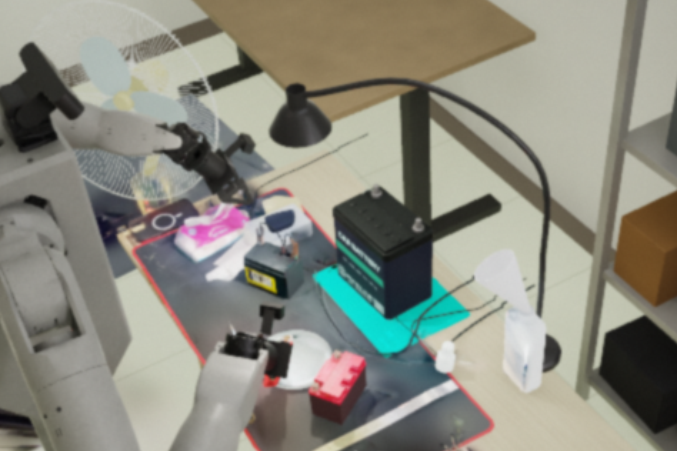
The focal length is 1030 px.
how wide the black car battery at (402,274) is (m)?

Approx. 0.29 m.

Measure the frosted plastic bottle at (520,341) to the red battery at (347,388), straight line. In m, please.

Approx. 0.34 m.

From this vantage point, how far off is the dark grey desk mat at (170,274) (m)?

Approx. 2.36 m.

